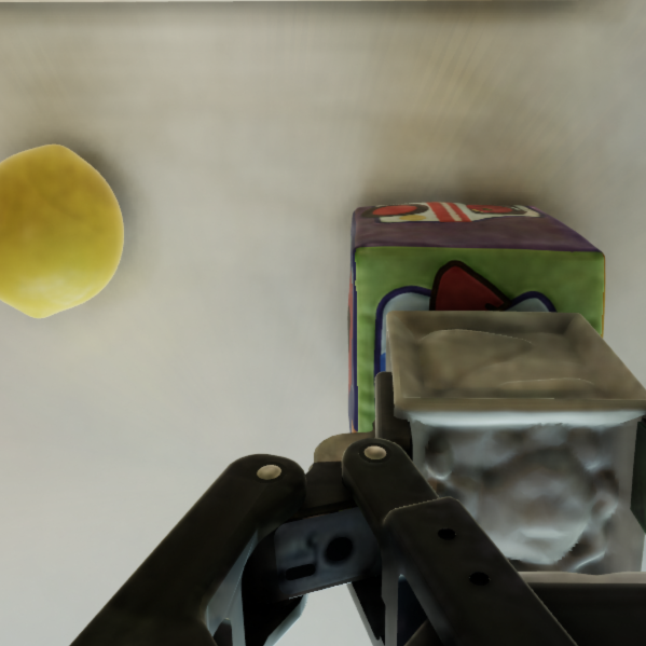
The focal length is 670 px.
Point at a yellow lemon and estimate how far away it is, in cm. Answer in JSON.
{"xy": [18, 245], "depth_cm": 22.3}
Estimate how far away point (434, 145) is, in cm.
26.7
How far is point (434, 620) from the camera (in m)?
0.081
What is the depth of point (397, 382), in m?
0.144
